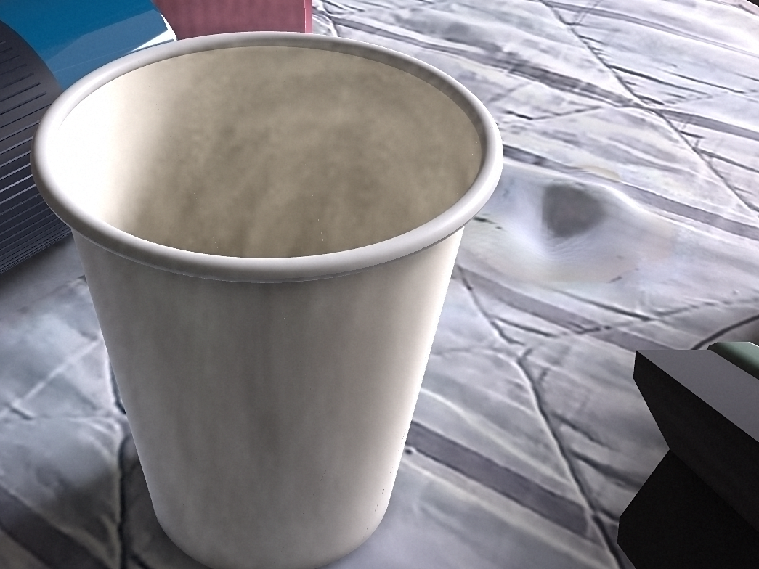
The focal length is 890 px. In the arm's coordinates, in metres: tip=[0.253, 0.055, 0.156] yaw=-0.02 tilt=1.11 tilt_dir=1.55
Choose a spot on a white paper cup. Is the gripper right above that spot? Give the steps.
White paper cup: pixel (266, 334)
Where the gripper would land: below the image
Error right in the image ≈ 0.001 m
Error up in the image ≈ 0.019 m
Image right, in the arm's axes = (cos(yaw), sin(yaw)) = (cos(-0.02), sin(-0.02)) = (1.000, -0.020)
Image up, in the arm's axes = (-sin(yaw), cos(yaw)) = (0.020, 1.000)
Move = error right × image right + error up × image up = 0.001 × (1.000, -0.020) + 0.019 × (0.020, 1.000) = (0.001, 0.019) m
New position = tip + move = (0.253, 0.055) + (0.001, 0.019) = (0.254, 0.074) m
Distance to move = √(0.001² + 0.019²) = 0.019 m
Lined up (within 0.02 m)? 0.019 < 0.02, so yes
